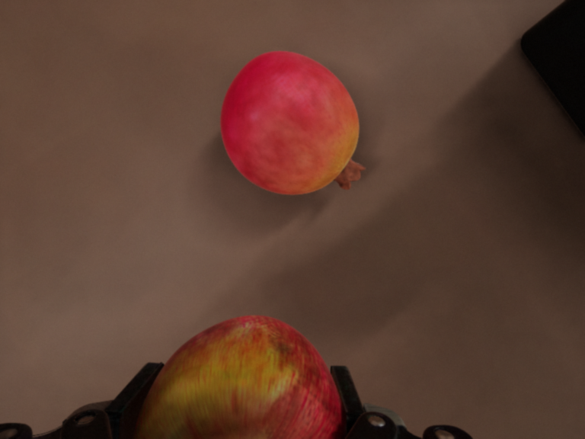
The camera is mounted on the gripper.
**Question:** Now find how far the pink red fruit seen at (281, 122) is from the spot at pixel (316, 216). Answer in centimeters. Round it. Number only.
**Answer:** 9

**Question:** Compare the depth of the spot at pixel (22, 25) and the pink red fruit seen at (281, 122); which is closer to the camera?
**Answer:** pink red fruit seen at (281, 122)

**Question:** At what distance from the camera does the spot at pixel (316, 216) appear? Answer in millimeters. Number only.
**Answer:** 229

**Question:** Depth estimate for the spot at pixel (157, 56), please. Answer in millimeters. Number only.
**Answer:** 222

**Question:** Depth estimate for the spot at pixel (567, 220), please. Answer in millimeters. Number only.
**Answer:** 237

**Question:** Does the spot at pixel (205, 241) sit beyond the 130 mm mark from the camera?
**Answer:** Yes.

